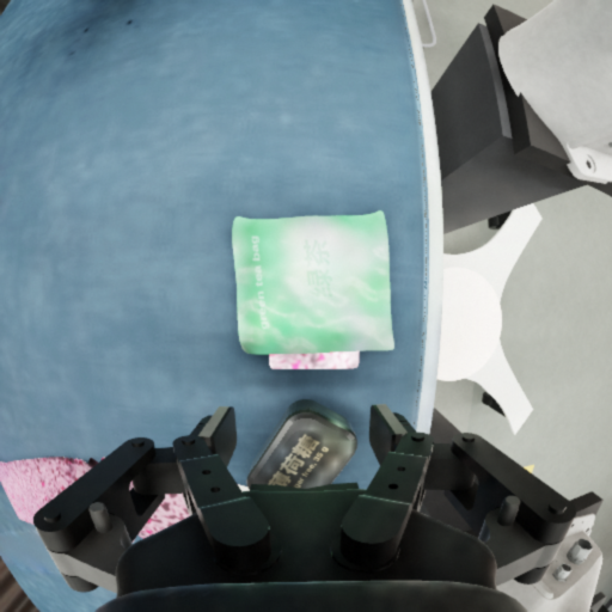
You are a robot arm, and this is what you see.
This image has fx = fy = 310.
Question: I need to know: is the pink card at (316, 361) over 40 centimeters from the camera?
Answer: Nope

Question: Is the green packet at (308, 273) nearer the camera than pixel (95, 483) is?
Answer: Nope

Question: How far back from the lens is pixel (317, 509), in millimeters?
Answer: Close to 67 millimeters.

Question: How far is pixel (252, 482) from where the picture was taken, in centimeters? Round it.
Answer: Somewhere near 17 centimeters.

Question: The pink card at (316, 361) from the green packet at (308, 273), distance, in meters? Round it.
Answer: approx 0.06 meters

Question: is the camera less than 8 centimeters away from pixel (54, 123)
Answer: Nope

